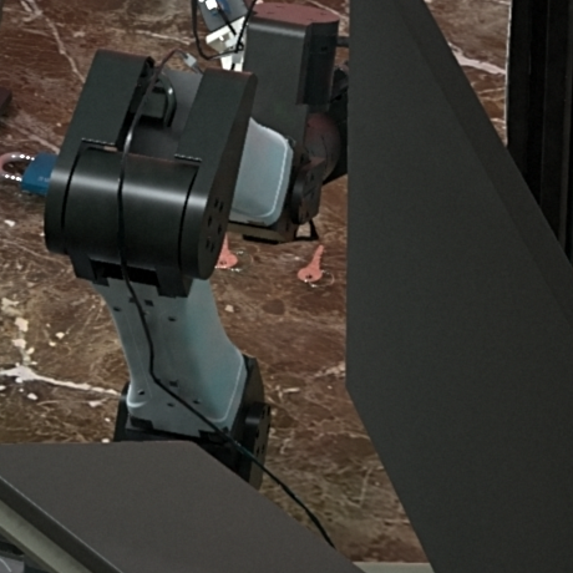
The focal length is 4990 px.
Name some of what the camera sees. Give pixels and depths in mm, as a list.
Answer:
- dark grey slab [133,530]: 2552 mm

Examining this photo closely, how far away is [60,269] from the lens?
3350 mm

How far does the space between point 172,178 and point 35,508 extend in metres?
0.273

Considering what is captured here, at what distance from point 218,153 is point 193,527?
295 millimetres

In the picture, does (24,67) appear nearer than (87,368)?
No

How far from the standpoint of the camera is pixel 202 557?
253.5 centimetres

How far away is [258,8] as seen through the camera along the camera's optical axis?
10.122ft

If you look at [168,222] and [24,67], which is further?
[24,67]

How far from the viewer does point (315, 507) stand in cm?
315.4

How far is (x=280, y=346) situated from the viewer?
3284 mm

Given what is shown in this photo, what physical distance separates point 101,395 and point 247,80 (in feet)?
1.606

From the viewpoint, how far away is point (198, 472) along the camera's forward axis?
2.589m

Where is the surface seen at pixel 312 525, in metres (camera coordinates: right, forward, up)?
(0.016, 3.141, -0.150)

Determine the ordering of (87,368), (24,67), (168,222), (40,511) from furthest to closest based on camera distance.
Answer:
1. (24,67)
2. (87,368)
3. (168,222)
4. (40,511)

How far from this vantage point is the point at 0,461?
2.596 meters

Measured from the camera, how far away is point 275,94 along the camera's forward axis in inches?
120.27

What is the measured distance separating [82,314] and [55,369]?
60mm

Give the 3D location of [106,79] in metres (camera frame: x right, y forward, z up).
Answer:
(-0.101, 2.810, 0.117)
